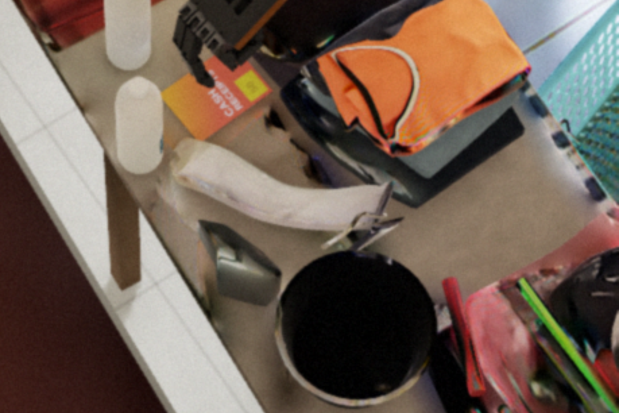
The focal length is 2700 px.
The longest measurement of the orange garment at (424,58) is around 0.31m.
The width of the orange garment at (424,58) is 0.19m.
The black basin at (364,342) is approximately 0.26m in width.
